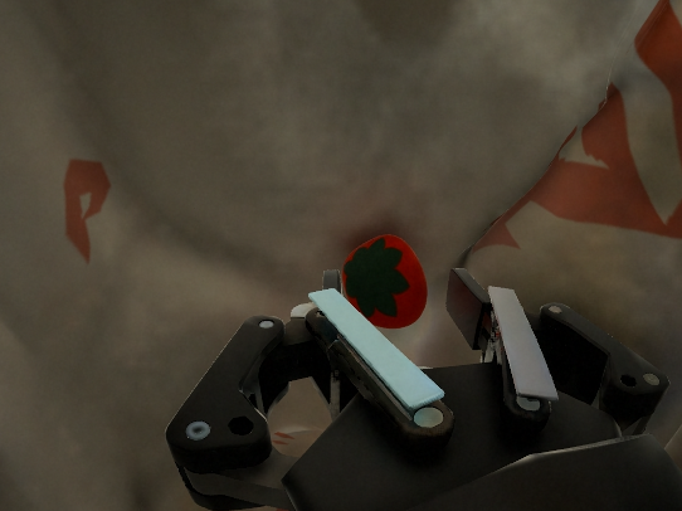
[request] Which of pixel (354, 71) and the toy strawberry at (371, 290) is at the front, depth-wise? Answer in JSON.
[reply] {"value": "pixel (354, 71)"}
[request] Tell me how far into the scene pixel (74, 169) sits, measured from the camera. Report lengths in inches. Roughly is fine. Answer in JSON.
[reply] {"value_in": 4}
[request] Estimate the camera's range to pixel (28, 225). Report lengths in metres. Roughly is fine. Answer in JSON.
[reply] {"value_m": 0.09}
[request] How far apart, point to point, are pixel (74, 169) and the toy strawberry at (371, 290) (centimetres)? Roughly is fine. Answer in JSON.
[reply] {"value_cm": 14}
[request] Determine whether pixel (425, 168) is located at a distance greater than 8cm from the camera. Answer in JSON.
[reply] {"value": true}
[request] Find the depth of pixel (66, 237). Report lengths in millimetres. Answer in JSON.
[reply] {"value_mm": 108}
